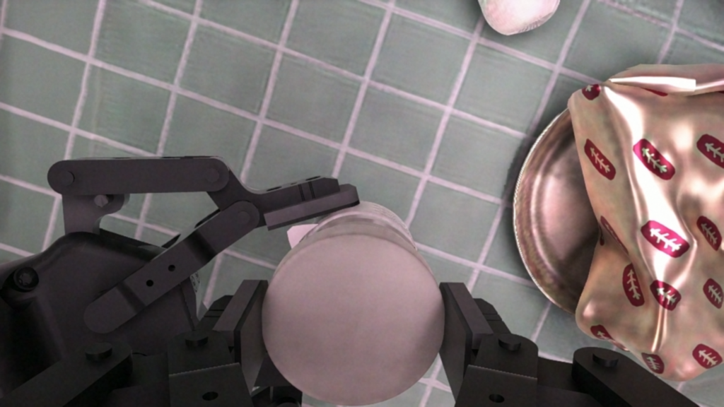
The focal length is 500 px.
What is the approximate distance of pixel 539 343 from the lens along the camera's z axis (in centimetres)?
29.9

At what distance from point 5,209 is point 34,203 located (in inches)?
0.67

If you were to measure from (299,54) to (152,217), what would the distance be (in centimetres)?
12.3

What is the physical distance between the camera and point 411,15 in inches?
10.38

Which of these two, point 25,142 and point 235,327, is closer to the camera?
point 235,327

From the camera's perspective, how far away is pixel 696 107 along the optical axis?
0.223m

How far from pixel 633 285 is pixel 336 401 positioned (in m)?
0.167

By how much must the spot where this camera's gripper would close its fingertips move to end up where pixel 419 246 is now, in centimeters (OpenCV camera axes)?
(3.5, -0.9, 13.6)

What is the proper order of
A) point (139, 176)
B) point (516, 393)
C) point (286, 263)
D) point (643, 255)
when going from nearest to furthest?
point (516, 393), point (286, 263), point (139, 176), point (643, 255)

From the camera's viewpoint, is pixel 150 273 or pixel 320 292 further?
pixel 150 273

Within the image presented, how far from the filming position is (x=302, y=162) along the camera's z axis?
27.8 centimetres

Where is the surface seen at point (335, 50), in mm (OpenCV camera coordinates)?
(-14, -80, 265)

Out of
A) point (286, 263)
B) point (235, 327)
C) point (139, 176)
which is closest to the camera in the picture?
point (235, 327)

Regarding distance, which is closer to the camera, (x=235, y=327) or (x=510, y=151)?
(x=235, y=327)

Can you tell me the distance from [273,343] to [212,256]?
0.053 meters

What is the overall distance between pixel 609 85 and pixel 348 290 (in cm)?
15.6

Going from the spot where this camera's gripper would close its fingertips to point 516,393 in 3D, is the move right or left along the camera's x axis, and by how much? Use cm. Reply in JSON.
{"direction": "right", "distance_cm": 2.8}

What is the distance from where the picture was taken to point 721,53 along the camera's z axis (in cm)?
26.4

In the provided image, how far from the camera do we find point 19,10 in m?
0.263

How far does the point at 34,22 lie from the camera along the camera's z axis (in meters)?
0.264

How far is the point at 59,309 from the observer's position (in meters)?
0.177

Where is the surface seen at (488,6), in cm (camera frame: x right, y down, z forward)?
(6.0, -9.4, 23.9)

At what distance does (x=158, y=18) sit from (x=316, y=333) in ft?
0.663

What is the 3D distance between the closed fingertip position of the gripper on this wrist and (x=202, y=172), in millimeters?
76

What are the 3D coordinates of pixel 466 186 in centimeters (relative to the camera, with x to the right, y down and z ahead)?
(5.8, -1.0, 28.0)

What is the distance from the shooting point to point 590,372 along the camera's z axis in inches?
3.94

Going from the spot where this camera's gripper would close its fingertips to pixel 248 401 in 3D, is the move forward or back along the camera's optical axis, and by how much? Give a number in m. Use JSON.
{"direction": "back", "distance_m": 0.073}
